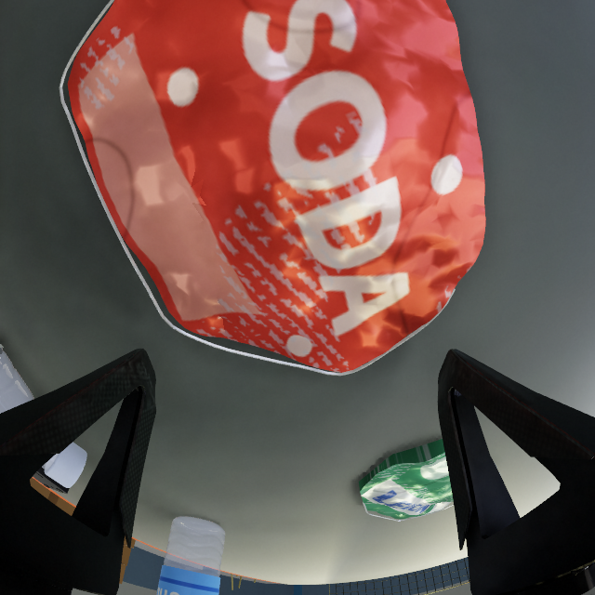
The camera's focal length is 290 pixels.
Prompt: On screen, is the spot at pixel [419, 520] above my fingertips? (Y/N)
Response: N

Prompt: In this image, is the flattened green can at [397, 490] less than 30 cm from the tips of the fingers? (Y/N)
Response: Y

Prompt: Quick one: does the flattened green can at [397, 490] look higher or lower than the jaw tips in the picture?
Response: lower

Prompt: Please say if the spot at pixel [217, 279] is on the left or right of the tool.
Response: left

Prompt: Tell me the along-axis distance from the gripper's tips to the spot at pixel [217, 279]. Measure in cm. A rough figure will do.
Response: about 1 cm

